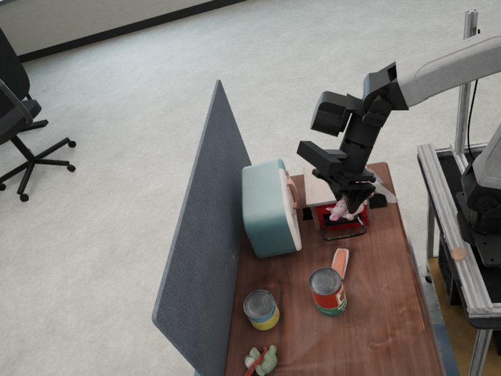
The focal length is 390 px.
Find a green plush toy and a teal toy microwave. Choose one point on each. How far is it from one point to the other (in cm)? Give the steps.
Green plush toy: pixel (252, 360), depth: about 75.2 cm
Teal toy microwave: pixel (262, 187), depth: about 90.4 cm
Difference in the image plane: about 33.3 cm
Depth difference = 90.4 - 75.2 = 15.2 cm
Straight-line distance = sqrt(difference in the image plane^2 + depth difference^2) = sqrt(33.3^2 + 15.2^2) = 36.6 cm
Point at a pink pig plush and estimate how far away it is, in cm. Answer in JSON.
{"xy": [341, 209], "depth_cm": 79.3}
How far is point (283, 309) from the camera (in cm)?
83.6
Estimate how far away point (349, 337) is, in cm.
75.4
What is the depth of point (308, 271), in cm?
88.6
